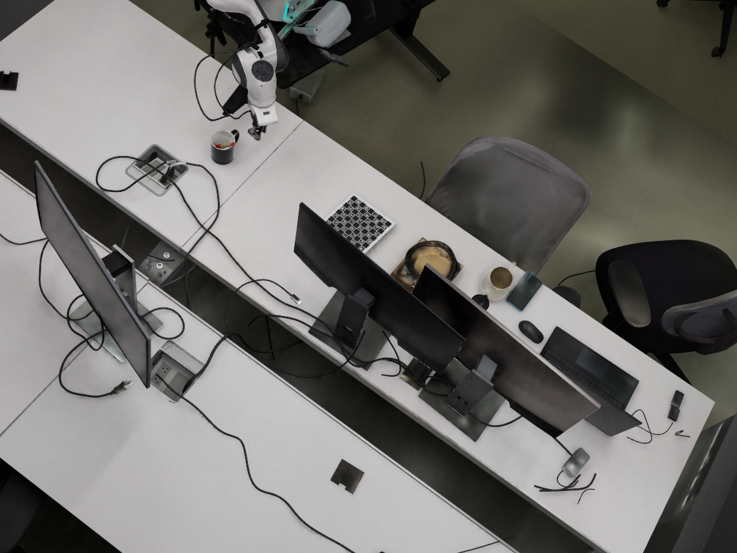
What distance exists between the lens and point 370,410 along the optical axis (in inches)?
134.94

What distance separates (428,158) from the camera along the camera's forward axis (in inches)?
157.42

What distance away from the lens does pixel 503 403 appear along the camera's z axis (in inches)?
108.04

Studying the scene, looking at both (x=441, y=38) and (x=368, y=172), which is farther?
(x=441, y=38)

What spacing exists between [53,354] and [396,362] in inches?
41.52

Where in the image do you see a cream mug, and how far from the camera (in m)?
(501,283), 2.829 m

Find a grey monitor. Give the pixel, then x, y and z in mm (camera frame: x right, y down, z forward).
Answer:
[75, 249], at (-797, -73, 2311)

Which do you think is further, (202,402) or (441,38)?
(441,38)

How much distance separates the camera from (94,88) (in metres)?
2.996

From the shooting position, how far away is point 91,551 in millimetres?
3043

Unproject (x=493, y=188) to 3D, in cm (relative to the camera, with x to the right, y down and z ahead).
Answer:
(43.5, -30.7, 292.3)

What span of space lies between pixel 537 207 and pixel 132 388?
1.464 m

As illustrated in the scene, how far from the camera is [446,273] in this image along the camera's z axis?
112.67 inches

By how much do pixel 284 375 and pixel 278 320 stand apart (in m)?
0.726

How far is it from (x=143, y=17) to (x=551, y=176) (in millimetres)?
1627

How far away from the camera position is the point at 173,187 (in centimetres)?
288.2

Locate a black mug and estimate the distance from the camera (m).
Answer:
(220, 153), 2.884 m

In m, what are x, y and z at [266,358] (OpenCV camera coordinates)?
(-0.416, 0.335, 3.450)

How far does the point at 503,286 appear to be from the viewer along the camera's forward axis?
2.825 m

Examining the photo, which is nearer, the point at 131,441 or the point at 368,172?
the point at 131,441
